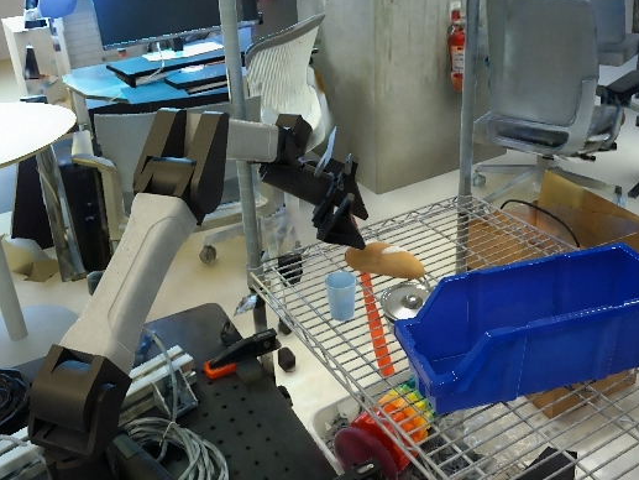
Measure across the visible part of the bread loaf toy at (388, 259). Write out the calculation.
Real size ≈ 13.8 cm
Edge pixels: (344, 252), (422, 265)
Size in the image = √((422 - 344)² + (265 - 252)²) = 79 px
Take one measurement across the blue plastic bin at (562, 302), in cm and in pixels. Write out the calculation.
Real size ≈ 17.3 cm
Edge pixels: (531, 260), (557, 388)
Size in the image = √((557 - 531)² + (388 - 260)²) = 131 px
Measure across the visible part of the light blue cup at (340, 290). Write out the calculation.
Real size ≈ 7.9 cm
Edge pixels: (340, 271), (340, 321)
Size in the image = 321 - 271 = 50 px
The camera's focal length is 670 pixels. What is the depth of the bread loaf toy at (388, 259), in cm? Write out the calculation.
Distance from the camera = focal length · real size / size in the image = 670 · 13.8 / 79 = 117.0 cm
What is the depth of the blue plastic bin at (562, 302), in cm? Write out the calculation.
Distance from the camera = focal length · real size / size in the image = 670 · 17.3 / 131 = 88.5 cm
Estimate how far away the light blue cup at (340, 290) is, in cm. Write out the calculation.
Distance from the camera = focal length · real size / size in the image = 670 · 7.9 / 50 = 105.9 cm
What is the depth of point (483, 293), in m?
0.939
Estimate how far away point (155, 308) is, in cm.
237.7
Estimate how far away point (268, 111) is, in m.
2.252
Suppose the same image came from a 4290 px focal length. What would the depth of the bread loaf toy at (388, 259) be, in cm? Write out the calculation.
Distance from the camera = focal length · real size / size in the image = 4290 · 13.8 / 79 = 749.4 cm
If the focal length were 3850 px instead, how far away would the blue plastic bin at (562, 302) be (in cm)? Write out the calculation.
Distance from the camera = focal length · real size / size in the image = 3850 · 17.3 / 131 = 508.4 cm
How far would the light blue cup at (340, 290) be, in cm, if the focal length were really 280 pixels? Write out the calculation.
Distance from the camera = focal length · real size / size in the image = 280 · 7.9 / 50 = 44.2 cm
